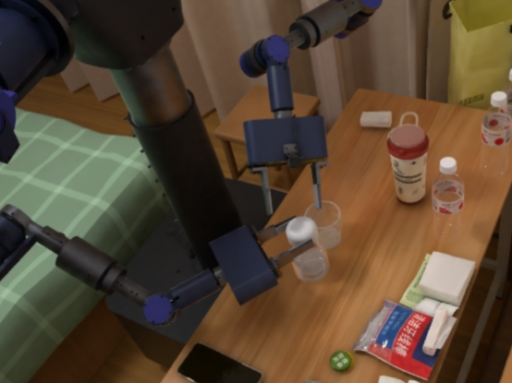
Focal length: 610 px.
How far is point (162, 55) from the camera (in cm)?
126.0
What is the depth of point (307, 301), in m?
1.249
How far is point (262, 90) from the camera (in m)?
2.269
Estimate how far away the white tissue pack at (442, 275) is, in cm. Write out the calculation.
Actual span ≈ 8.7 cm
Edges: (425, 270), (468, 284)
Span in the image = √((468 − 425)² + (284 − 270)²) = 45 px
Distance = focal length × actual span ÷ span in the image = 610 × 8.7 ÷ 45 = 117.9 cm
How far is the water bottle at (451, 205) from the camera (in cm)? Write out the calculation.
Actual span ≈ 6.0 cm
Edges: (432, 205), (463, 205)
Span in the image = 463 − 432 = 31 px
Distance = focal length × actual span ÷ span in the image = 610 × 6.0 ÷ 31 = 118.1 cm
